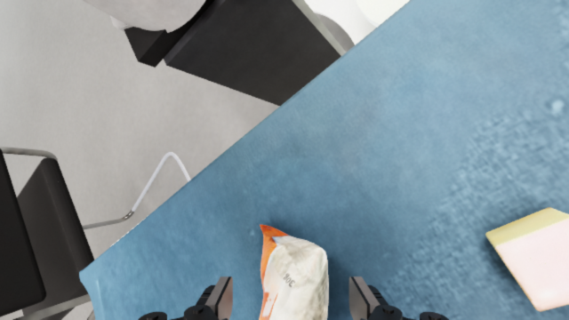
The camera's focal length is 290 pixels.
**How far from the camera would you say pixel <416, 138> is? Measure in centimetres. A rough figure will do. Digits only.**
20

**Can you see whether pixel <517, 192> or pixel <405, 81> is farther from the camera?**
pixel <405, 81>

**Depth to pixel <387, 271>, please. Measure in centimetres. A rough figure will do. Digits only.**
20

**between pixel <294, 96> and pixel <530, 2> which is further from camera**
pixel <294, 96>

